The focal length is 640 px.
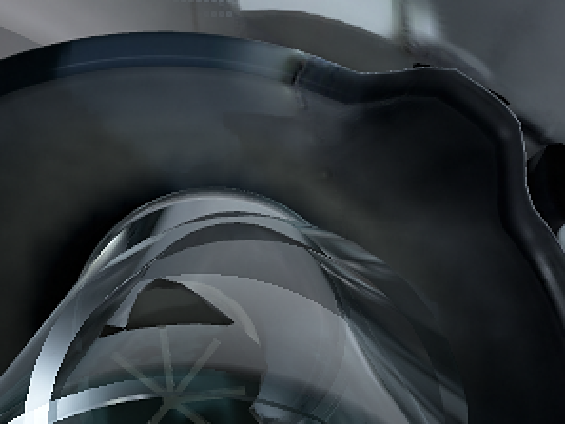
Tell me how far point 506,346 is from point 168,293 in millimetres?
171

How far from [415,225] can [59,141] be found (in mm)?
133

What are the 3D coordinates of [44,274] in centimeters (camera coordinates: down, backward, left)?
(3.7, -36.6, 14.0)

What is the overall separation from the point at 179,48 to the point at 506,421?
0.166 meters

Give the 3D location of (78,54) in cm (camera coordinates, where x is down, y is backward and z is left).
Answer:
(-4.3, -17.2, 5.6)

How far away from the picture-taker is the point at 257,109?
0.687 ft

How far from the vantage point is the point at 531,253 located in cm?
18.5

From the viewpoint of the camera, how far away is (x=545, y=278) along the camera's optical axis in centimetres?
18.6

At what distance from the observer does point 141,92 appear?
19.7cm

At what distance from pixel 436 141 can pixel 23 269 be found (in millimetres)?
231

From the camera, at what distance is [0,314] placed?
12.66 inches

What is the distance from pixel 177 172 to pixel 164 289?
268mm

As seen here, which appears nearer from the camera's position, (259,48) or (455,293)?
(259,48)

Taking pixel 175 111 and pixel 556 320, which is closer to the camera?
pixel 556 320

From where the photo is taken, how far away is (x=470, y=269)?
22.0 cm

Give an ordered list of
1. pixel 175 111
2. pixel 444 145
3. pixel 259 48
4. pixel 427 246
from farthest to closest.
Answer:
pixel 427 246
pixel 175 111
pixel 444 145
pixel 259 48

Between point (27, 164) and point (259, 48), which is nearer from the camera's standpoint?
point (259, 48)

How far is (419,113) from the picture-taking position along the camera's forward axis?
194mm

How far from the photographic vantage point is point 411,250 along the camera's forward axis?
257 millimetres

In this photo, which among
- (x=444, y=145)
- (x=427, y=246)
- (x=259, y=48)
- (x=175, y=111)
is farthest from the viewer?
(x=427, y=246)

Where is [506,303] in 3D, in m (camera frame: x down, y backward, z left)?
(0.029, -0.209, -0.071)

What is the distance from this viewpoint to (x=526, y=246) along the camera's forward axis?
185 mm

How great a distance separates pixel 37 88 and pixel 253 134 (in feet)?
0.289
